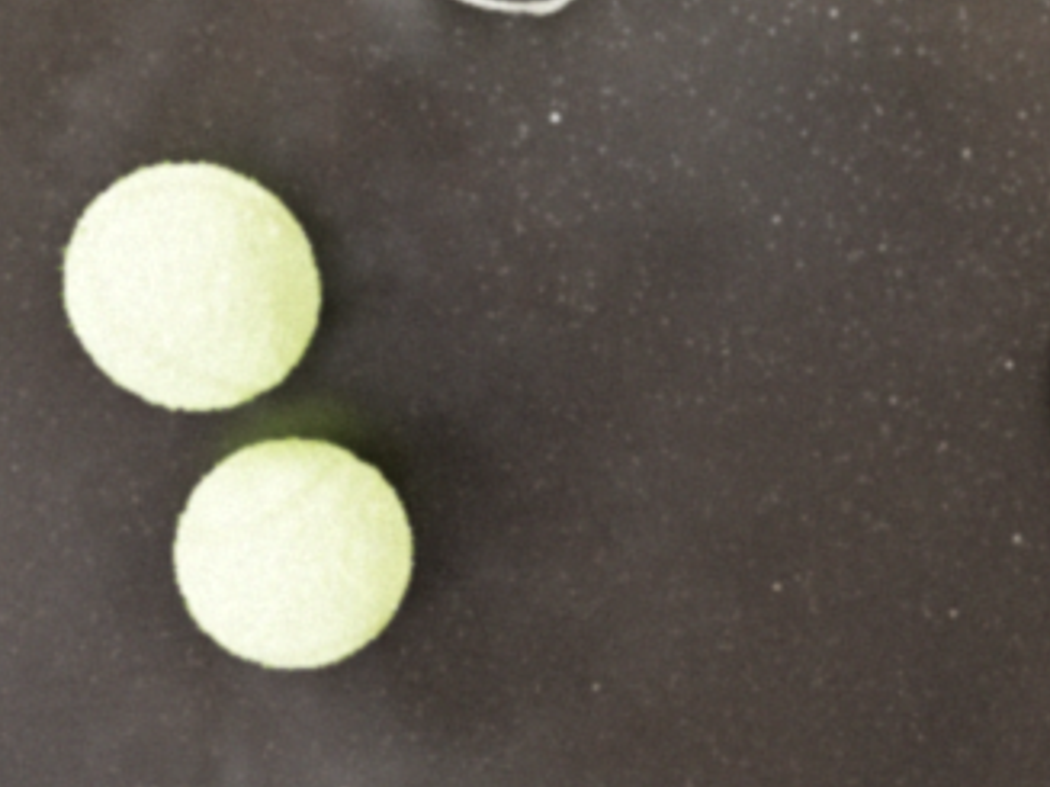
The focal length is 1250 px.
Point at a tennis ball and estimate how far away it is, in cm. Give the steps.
Location: (245, 290)
Edges: (113, 378), (269, 196)
Span in the image = √((269 − 113)² + (378 − 196)²) = 240 px
True span ≈ 6.6 cm
Depth = focal length × true span / span in the image = 1250 × 6.6 / 240 = 34.4 cm
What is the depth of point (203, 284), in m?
0.326
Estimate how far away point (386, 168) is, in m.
0.391
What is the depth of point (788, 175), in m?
0.412
